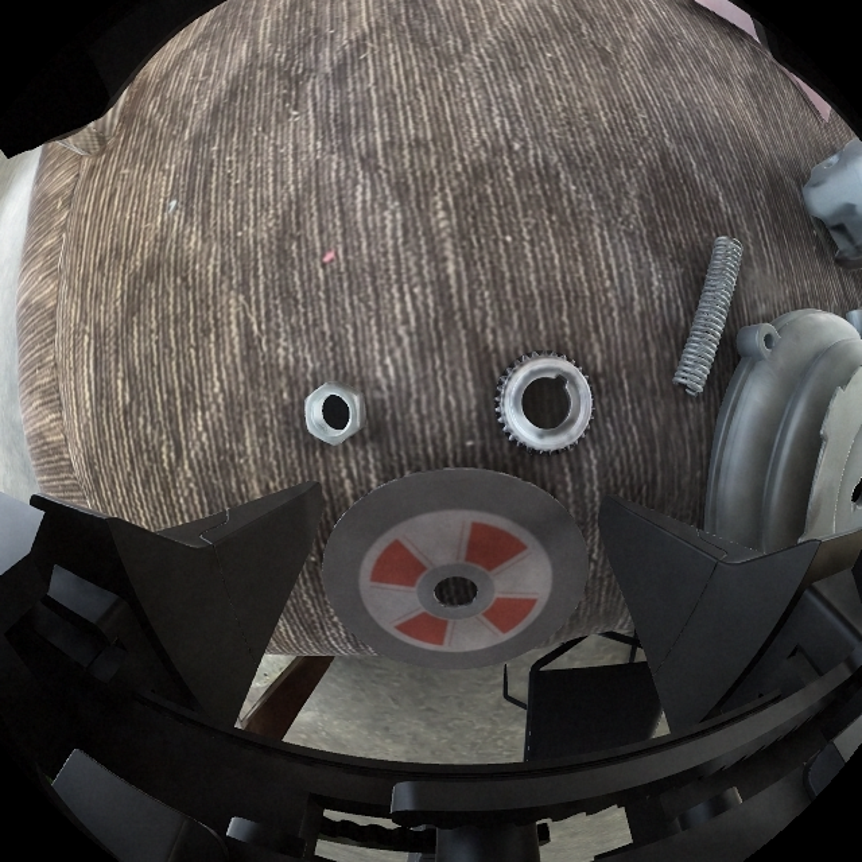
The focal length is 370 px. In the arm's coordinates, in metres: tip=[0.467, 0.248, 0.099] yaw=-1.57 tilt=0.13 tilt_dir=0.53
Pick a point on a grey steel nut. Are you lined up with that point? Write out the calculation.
Grey steel nut: pixel (337, 410)
Spot straight below the gripper: (464, 502)
Gap right in the picture ~ -0.046 m
Gap up in the picture ~ 0.024 m
Picture right, in the arm's axes = (cos(yaw), sin(yaw)) = (cos(-1.57), sin(-1.57)) = (0.001, -1.000)
Picture up, in the arm's axes = (-sin(yaw), cos(yaw)) = (1.000, 0.001)
Move = gap right * picture right + gap up * picture up = -0.046 * (0.001, -1.000) + 0.024 * (1.000, 0.001) = (0.024, 0.046) m
Target = tip + move = (0.467, 0.248) + (0.024, 0.046) = (0.491, 0.294) m
Length of the move = sqrt(0.024**2 + 0.046**2) = 0.052 m
Lined up (within 0.02 m)? 0.052 >= 0.02, so no
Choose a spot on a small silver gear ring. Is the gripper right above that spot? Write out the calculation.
Small silver gear ring: pixel (554, 400)
Spot straight below the gripper: (464, 502)
Gap right in the picture ~ 0.027 m
Gap up in the picture ~ 0.032 m
Picture right, in the arm's axes = (cos(yaw), sin(yaw)) = (cos(-1.57), sin(-1.57)) = (0.001, -1.000)
Picture up, in the arm's axes = (-sin(yaw), cos(yaw)) = (1.000, 0.001)
Move = gap right * picture right + gap up * picture up = 0.027 * (0.001, -1.000) + 0.032 * (1.000, 0.001) = (0.032, -0.027) m
Target = tip + move = (0.467, 0.248) + (0.032, -0.027) = (0.499, 0.221) m
Length of the move = sqrt(0.032**2 + (-0.027)**2) = 0.042 m
Lined up (within 0.02 m)? 0.042 >= 0.02, so no
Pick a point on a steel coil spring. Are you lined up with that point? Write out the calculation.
Steel coil spring: pixel (725, 270)
Spot straight below the gripper: (464, 502)
Gap right in the picture ~ 0.092 m
Gap up in the picture ~ 0.087 m
Picture right, in the arm's axes = (cos(yaw), sin(yaw)) = (cos(-1.57), sin(-1.57)) = (0.001, -1.000)
Picture up, in the arm's axes = (-sin(yaw), cos(yaw)) = (1.000, 0.001)
Move = gap right * picture right + gap up * picture up = 0.092 * (0.001, -1.000) + 0.087 * (1.000, 0.001) = (0.087, -0.092) m
Target = tip + move = (0.467, 0.248) + (0.087, -0.092) = (0.554, 0.156) m
Length of the move = sqrt(0.087**2 + (-0.092)**2) = 0.127 m
Lined up (within 0.02 m)? 0.127 >= 0.02, so no
